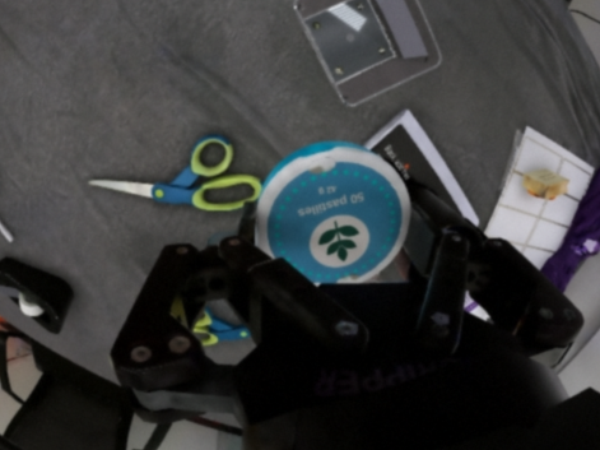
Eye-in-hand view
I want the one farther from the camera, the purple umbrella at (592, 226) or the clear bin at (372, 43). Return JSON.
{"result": "purple umbrella"}
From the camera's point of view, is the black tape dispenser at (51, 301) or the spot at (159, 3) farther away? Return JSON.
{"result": "black tape dispenser at (51, 301)"}
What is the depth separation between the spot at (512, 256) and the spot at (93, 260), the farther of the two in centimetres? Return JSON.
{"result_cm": 26.0}
